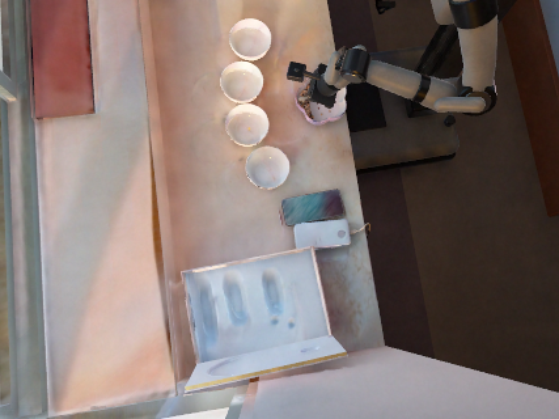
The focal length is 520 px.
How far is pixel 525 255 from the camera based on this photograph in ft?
7.116

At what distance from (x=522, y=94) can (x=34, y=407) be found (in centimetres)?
217.3

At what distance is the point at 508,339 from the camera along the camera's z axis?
2.100 metres

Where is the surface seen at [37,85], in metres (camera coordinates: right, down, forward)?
(-0.589, -0.301, 1.302)

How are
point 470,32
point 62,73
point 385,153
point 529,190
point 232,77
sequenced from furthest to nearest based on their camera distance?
point 529,190
point 385,153
point 232,77
point 62,73
point 470,32

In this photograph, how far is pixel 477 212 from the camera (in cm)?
220.2

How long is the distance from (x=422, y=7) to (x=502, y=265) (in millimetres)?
1219

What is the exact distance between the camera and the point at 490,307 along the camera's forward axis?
2.125 m

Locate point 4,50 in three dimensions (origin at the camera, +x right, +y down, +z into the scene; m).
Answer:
(-0.647, -0.375, 1.262)

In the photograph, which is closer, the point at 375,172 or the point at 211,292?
the point at 211,292

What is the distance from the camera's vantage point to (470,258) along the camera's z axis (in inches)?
85.15

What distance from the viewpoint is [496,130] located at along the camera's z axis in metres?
2.277

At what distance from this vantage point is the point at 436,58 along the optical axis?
1.681 m

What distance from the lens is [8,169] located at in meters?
1.232

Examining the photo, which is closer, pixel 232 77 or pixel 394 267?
pixel 232 77

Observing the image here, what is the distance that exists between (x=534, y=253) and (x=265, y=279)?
54.73 inches

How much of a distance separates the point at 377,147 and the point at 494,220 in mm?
622
